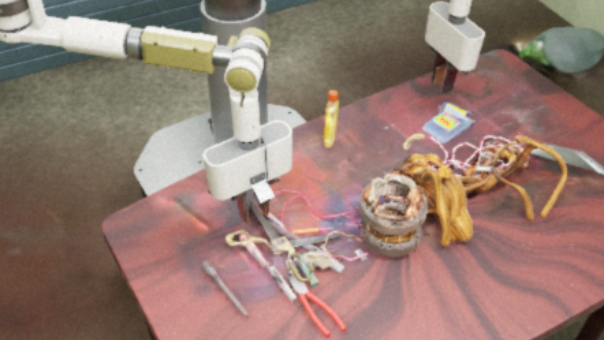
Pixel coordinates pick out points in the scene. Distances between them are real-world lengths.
1. Let me check the distance from the spot at pixel 313,64 to the spot at pixel 500,254.
1.80 meters
2. distance from camera to the motor stator at 402,223?
1.27 meters
3. For this image, determine the depth of the dark rod at 213,275.
1.29 meters
4. Tell me if the scissors at 278,249 is beyond 0.69 meters from the camera.
yep
5. Which is more close to camera, the spot at pixel 246,219 or the spot at pixel 88,307?
the spot at pixel 246,219
